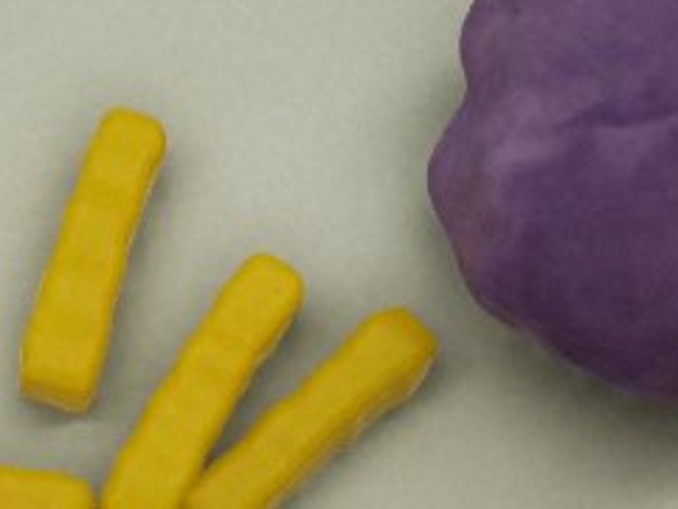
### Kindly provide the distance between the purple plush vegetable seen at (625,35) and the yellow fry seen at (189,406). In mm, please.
91 mm

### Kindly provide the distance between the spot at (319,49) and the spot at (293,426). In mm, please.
76 mm

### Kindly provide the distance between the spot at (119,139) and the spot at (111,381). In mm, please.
40 mm

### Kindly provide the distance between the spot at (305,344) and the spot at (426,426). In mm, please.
25 mm

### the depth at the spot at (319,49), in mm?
354 mm

